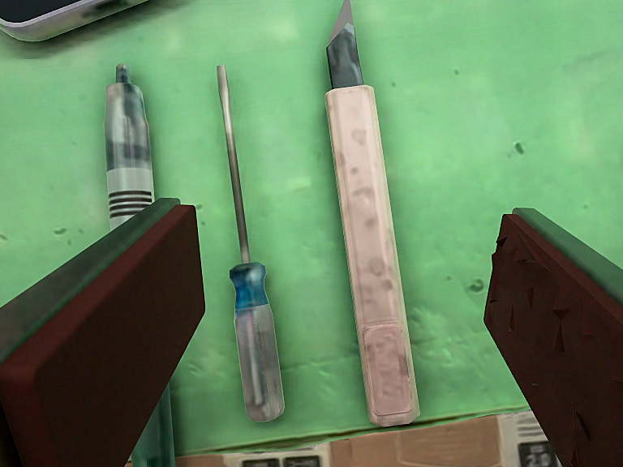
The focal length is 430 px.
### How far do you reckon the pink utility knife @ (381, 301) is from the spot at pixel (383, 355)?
About 1.7 centimeters apart.

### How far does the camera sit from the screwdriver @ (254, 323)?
I'd say 13.9 centimeters.

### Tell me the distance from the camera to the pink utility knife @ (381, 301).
Roughly 14.0 centimeters from the viewpoint.

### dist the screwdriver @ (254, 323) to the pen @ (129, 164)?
Close to 6.6 centimeters.

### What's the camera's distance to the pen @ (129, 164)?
Somewhere near 14.4 centimeters.

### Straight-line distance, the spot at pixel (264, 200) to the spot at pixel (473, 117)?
Around 8.0 centimeters, point to point.

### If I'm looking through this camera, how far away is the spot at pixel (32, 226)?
Maybe 15.7 centimeters.

